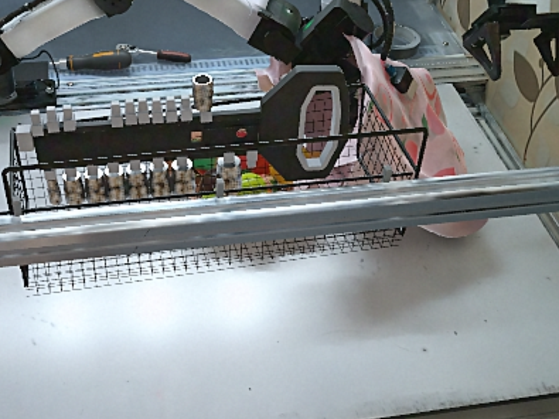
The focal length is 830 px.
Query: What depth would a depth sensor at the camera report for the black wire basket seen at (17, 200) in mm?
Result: 654 millimeters.
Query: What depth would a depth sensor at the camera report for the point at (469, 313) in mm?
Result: 1188 millimeters.
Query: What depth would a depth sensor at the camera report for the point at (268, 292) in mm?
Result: 1181 millimeters.
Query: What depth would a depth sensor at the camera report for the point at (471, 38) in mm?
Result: 1234 millimeters.
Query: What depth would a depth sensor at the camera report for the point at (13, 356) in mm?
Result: 1055 millimeters.
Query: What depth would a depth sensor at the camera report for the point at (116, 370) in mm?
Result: 1056 millimeters.
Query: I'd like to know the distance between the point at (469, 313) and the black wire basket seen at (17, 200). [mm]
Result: 734 millimeters.
